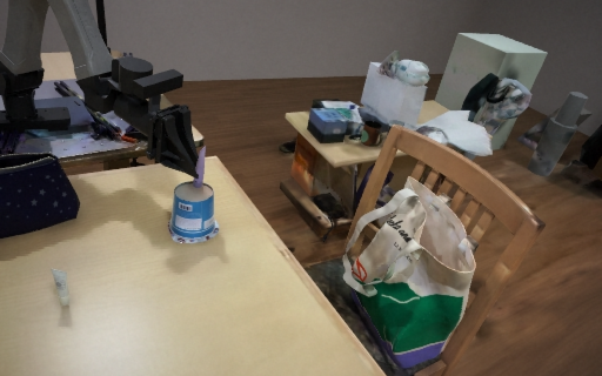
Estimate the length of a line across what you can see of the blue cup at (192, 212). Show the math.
Physical size ≈ 7.6 cm
Endpoints: (171, 212), (213, 212)
Size in the image = 213 - 171 = 42 px
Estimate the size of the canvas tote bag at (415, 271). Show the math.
Physical size ≈ 32.3 cm
Endpoints: (376, 209), (453, 330)
Size in the image = √((453 - 376)² + (330 - 209)²) = 143 px
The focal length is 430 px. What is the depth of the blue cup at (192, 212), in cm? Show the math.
Distance from the camera = focal length · physical size / size in the image = 430 · 7.6 / 42 = 77.8 cm
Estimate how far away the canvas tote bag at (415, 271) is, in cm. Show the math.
Distance from the camera = focal length · physical size / size in the image = 430 · 32.3 / 143 = 97.1 cm
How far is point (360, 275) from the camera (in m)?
1.123
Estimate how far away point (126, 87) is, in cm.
77.5
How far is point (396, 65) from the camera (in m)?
2.154
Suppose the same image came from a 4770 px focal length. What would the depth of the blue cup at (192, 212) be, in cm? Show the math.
Distance from the camera = focal length · physical size / size in the image = 4770 · 7.6 / 42 = 863.1 cm
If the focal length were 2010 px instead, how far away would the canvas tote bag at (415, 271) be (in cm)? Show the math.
Distance from the camera = focal length · physical size / size in the image = 2010 · 32.3 / 143 = 454.0 cm
